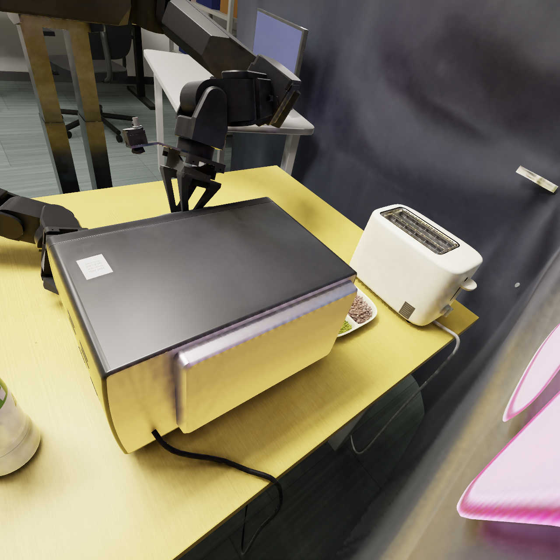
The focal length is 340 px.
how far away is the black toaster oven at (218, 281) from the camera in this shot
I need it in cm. 41.0 centimeters
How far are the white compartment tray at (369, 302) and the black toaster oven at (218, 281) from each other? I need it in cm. 40.6 centimeters
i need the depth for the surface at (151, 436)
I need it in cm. 41.8 centimeters
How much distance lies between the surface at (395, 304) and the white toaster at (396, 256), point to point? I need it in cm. 10.5 centimeters
